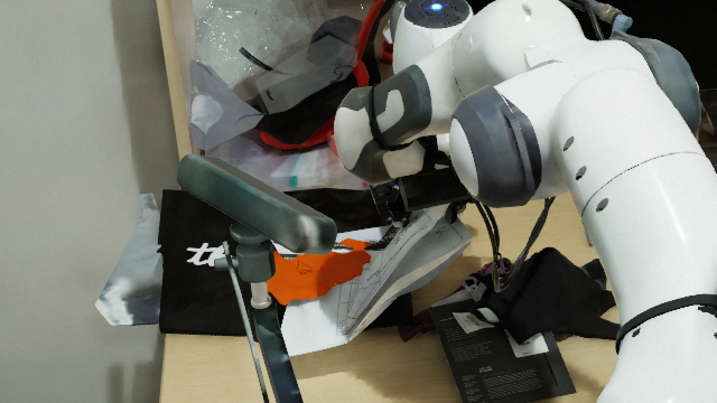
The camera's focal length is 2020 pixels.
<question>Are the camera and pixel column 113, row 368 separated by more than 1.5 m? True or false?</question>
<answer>True.</answer>
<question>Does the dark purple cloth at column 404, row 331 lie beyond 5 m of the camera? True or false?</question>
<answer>False.</answer>
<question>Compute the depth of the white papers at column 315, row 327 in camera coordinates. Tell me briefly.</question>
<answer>2.30 m.</answer>
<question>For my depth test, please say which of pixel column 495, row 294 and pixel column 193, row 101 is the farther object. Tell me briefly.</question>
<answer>Pixel column 193, row 101, it's more distant.</answer>
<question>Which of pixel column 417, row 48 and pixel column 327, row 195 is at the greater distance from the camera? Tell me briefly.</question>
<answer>Pixel column 327, row 195 is the more distant one.</answer>
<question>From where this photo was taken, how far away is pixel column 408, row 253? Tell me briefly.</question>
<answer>Estimated at 2.35 m.</answer>
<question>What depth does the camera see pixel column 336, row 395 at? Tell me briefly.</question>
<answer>Close to 2.28 m.</answer>
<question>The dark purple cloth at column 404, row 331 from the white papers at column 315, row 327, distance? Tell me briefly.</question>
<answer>That's roughly 0.12 m.</answer>
